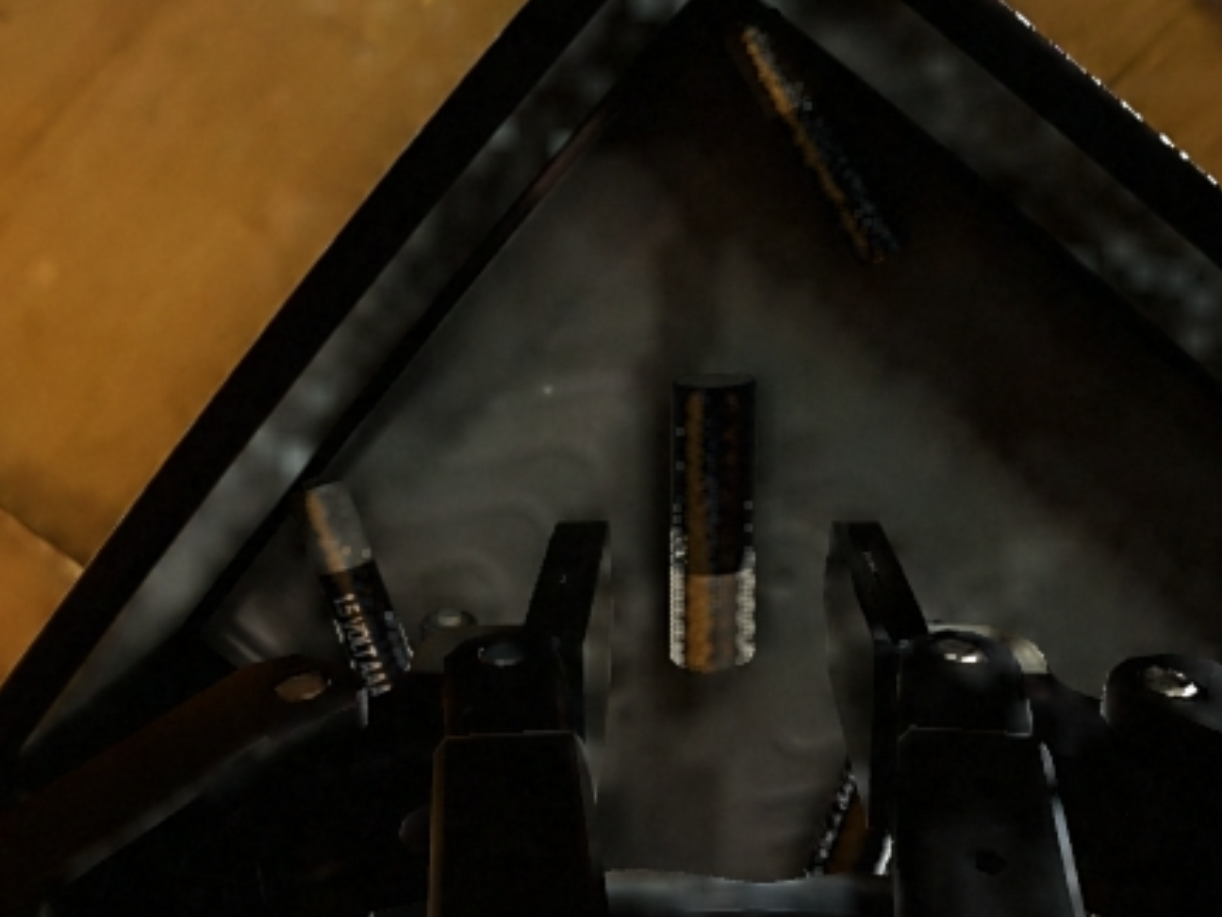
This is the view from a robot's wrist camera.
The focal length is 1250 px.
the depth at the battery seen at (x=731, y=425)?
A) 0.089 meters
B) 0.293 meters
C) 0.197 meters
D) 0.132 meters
C
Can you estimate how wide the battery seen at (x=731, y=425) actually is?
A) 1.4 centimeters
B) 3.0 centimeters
A
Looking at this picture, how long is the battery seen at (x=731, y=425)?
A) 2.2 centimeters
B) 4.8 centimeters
B
